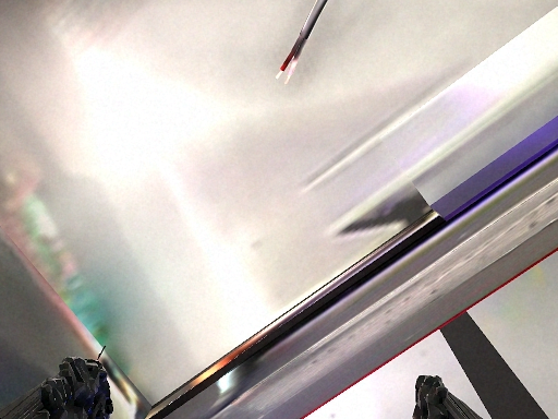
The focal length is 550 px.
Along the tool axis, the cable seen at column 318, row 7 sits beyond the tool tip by 11 cm.
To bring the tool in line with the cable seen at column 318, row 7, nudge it right.
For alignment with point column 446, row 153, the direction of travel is right.
